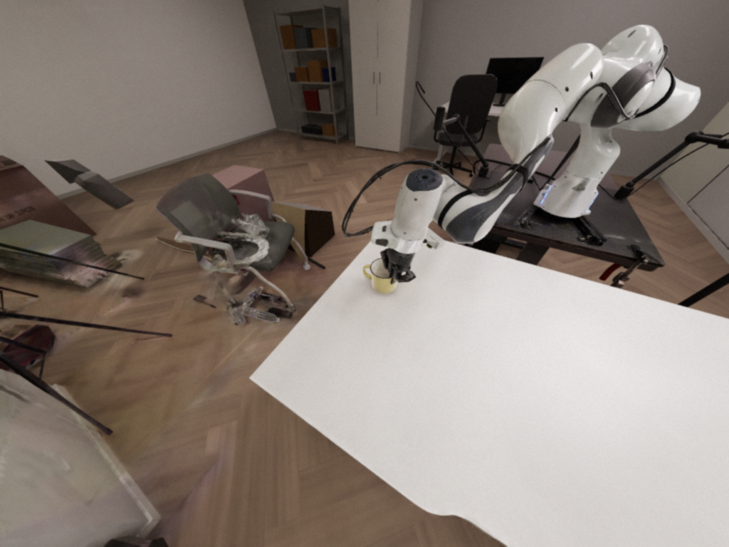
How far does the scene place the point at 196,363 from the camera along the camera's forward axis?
4.370ft

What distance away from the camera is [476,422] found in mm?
482

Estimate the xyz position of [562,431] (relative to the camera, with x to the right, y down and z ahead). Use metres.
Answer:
(0.422, 0.335, 0.466)

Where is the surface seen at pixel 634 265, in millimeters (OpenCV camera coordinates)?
(917, -28, 743)

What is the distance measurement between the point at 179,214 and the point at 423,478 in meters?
1.515

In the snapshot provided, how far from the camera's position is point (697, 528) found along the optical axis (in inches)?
14.47

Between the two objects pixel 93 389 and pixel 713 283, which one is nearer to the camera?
pixel 713 283

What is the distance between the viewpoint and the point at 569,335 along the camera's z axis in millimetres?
616

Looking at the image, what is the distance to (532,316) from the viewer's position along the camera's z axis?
0.663m

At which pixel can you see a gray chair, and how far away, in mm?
(186, 199), 1247 mm

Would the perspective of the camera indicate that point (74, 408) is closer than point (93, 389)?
Yes

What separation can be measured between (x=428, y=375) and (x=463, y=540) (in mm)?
825

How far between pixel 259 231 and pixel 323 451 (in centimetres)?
127.6

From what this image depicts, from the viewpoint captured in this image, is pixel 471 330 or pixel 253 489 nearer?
pixel 471 330

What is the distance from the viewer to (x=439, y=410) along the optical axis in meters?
0.500

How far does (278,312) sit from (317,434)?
779 millimetres

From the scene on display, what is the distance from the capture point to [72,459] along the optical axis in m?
0.858

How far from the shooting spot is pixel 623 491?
0.401 m

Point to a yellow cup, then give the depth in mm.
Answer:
[376,269], 758 mm
